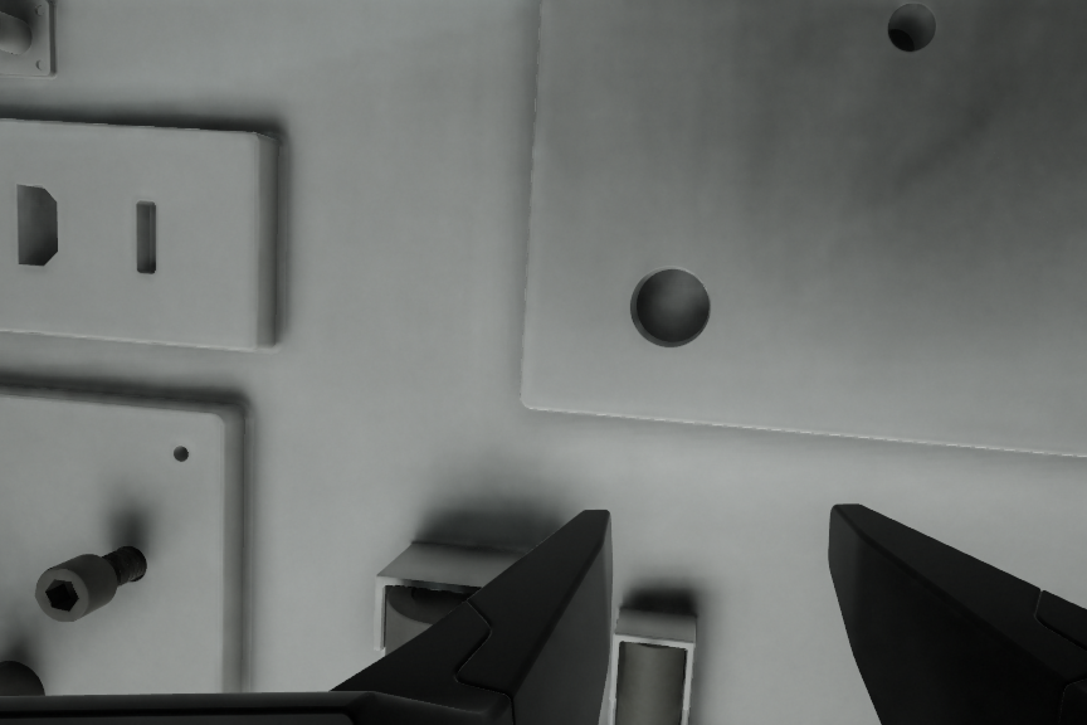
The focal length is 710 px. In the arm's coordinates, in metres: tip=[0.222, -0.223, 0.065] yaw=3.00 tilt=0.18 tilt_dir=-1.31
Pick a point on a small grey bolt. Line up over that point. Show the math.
Small grey bolt: at (79, 582)
Going straight down, the gripper lands at: (713, 452)
Error right in the picture: about -0.138 m
Error up in the picture: about -0.022 m
Picture right, in the arm's axes = (cos(yaw), sin(yaw)) = (cos(3.00), sin(3.00)) = (-0.990, 0.141)
Picture up, in the arm's axes = (-sin(yaw), cos(yaw)) = (-0.141, -0.990)
Move = error right * picture right + error up * picture up = -0.138 * (-0.990, 0.141) + (-0.022) * (-0.141, -0.990) = (0.140, 0.002) m
New position = tip + move = (0.222, -0.223) + (0.140, 0.002) = (0.362, -0.221) m
Length of the move = sqrt(0.140^2 + 0.002^2) = 0.140 m
Lined up to begin with (within 0.02 m)? 0.140 >= 0.02, so no
